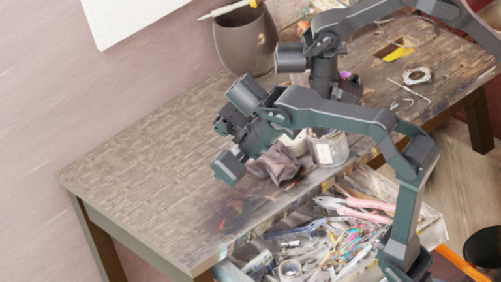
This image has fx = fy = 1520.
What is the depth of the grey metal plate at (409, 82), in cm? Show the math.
True size ≈ 6.4 cm
Opposite edges: (402, 77), (430, 73)
Apparent size = √((430 - 402)² + (77 - 73)²) = 28 px
Depth = focal length · true size / apparent size = 1520 · 6.4 / 28 = 347.4 cm
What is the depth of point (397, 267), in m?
2.799
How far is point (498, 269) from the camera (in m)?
3.630
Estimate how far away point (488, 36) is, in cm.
311.7
